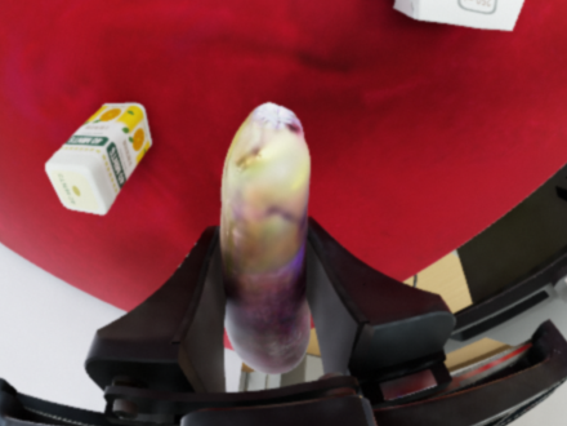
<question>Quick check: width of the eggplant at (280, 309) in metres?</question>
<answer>0.028 metres</answer>
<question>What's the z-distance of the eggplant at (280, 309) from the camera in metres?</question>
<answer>0.102 metres</answer>
